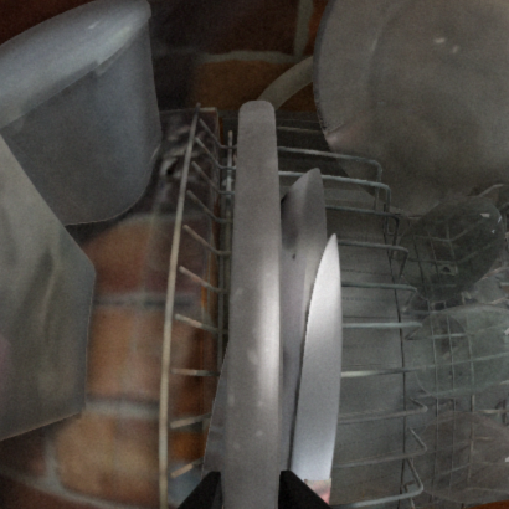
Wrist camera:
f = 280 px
> What is the remaining forward travel for the fingers to reach the kitchen knife at <322, 373>, in centimeters? Answer in a sentence.
The axial distance from the jaws to the kitchen knife at <322, 373> is 5.3 cm.
> What is the remaining forward travel for the fingers to reach the wire dish rack at <379, 417>, in centimeters? Answer in a sentence.
The axial distance from the jaws to the wire dish rack at <379, 417> is 4.7 cm.
> What is the remaining forward travel for the fingers to reach the drinking glass at <479, 451>, in centimeters? Answer in a sentence.
The axial distance from the jaws to the drinking glass at <479, 451> is 3.2 cm.
> Lateral shift needed to align the end effector with the drinking glass at <479, 451>, in centimeters? Answer in a sentence.
The left/right gap between the gripper fingers and the drinking glass at <479, 451> measures 14.2 cm to the right.
> Side of the kitchen knife at <322, 373> with respect to the end effector: left or right? Answer in a sentence.
Measured against the claw, the kitchen knife at <322, 373> lies right.
> For alignment with the wire dish rack at <379, 417>, would you move the gripper left or right? Answer in a sentence.
Horizontally, the wire dish rack at <379, 417> is offset from the gripper to the right.
> Say whether I should move up or down, in my camera's view, to point at the drinking glass at <479, 451>. Answer in a sentence.
For the fingers to point right at the drinking glass at <479, 451>, the wrist-cam view says move down.
